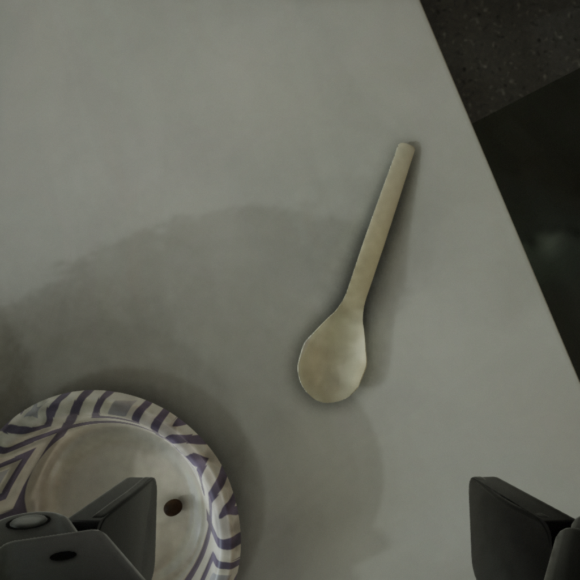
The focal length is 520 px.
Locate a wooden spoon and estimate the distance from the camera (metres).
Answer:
(338, 337), 0.284 metres

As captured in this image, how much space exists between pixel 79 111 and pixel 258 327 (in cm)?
16.4

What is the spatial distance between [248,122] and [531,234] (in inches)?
15.77

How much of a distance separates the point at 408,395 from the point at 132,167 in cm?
20.4

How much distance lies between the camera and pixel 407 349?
28.4 centimetres

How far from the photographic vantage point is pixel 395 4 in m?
0.282

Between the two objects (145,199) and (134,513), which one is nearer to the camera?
(134,513)

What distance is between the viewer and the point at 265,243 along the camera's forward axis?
29.2cm

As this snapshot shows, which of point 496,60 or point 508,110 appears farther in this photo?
point 496,60

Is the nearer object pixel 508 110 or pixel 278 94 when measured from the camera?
pixel 278 94

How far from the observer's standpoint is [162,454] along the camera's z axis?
29.9 cm

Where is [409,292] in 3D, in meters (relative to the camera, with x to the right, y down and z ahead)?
(0.065, 0.001, 0.284)

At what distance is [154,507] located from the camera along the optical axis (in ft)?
0.379

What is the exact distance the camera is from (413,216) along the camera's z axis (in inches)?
11.13

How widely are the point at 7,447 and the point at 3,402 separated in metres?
0.048

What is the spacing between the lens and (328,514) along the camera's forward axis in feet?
0.953

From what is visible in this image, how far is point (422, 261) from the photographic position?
11.12 inches

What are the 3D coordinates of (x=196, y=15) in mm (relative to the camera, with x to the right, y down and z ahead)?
(-53, -156, 294)
